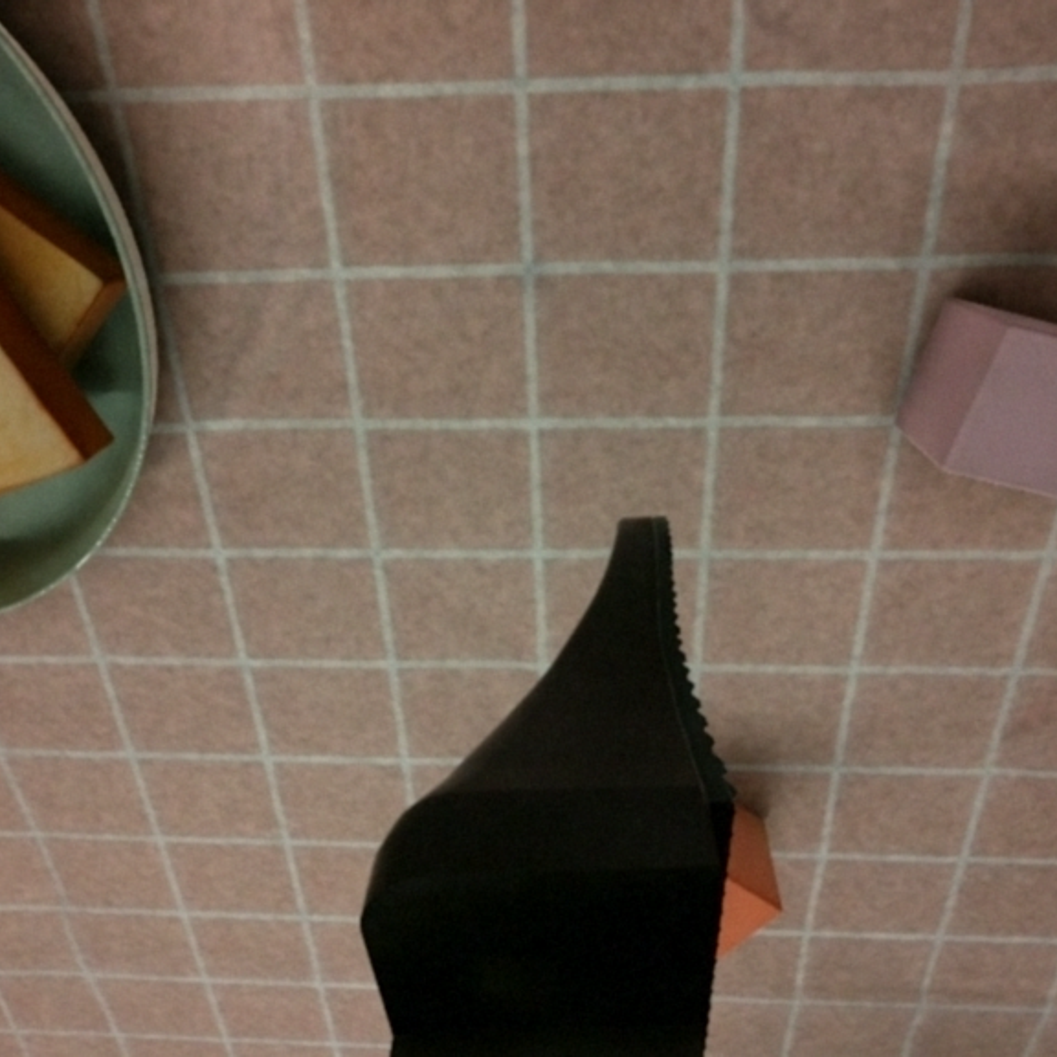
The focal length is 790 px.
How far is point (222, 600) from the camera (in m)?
0.237
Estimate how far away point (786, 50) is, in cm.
16.8
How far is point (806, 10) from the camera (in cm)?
16.5
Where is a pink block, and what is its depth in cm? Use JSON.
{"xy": [1041, 430], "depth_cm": 16.7}
